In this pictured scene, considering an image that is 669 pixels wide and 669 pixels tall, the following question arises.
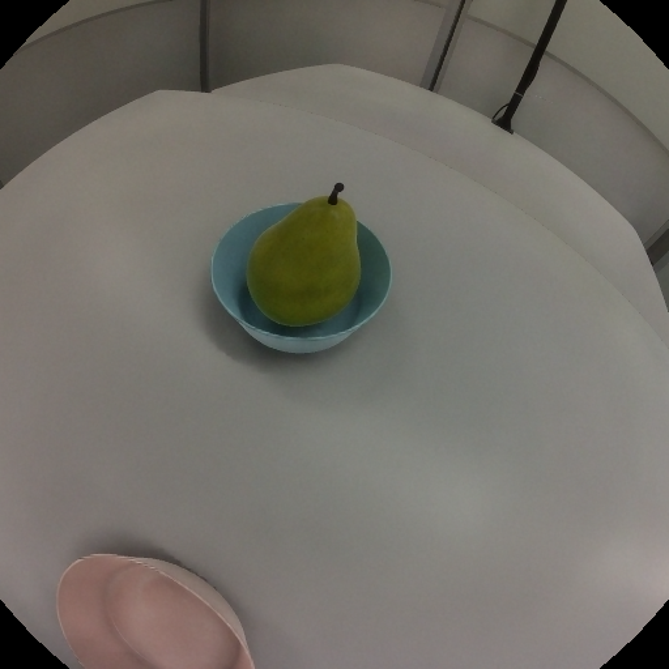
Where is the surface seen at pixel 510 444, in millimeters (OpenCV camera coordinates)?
(138, 86, 191)

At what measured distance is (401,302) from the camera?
0.777 feet

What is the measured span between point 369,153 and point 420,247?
0.626ft

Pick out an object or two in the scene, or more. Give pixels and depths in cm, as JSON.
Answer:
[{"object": "green pear", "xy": [306, 277], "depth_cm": 16.1}]

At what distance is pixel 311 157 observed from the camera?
32.9 cm

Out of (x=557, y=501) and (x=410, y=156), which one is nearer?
(x=557, y=501)

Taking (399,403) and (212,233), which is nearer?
(399,403)

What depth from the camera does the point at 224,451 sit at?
16.4 cm

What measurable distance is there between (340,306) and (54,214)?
39.9 centimetres

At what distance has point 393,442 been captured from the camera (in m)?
0.18

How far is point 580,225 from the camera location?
41.3cm

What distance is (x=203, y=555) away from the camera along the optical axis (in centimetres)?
13.0

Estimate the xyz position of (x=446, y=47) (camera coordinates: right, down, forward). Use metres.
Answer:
(0.350, -0.898, 0.556)

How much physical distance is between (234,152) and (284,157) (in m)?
0.07

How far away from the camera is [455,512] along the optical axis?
16.3cm

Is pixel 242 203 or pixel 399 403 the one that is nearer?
pixel 399 403

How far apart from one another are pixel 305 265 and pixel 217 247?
7.0 cm

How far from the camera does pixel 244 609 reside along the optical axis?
0.382 ft
